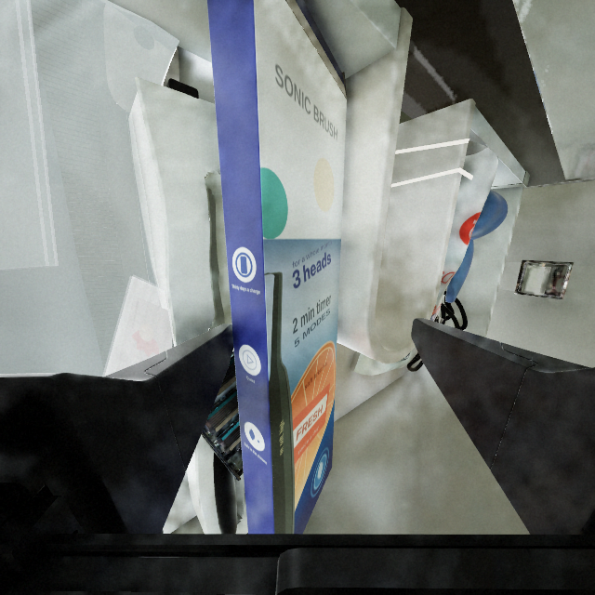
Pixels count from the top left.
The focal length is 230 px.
What's the camera's distance to the surface at (x=156, y=85)?

Depth: 93 mm.

Quick one: depth of the surface at (x=309, y=281)?

The depth is 122 mm.

Does the toothbrush box seen at (x=286, y=366) appear closer to the camera than the surface at (x=240, y=200) in this picture? Return a boolean.

False

Can you see whether the surface at (x=153, y=182) or the surface at (x=378, y=488) is farther from the camera?

That would be the surface at (x=378, y=488).

What distance is the surface at (x=176, y=118) from the camera at?

It's 99 mm away.

Let me know the depth of the surface at (x=548, y=9).

Roughly 103 mm.

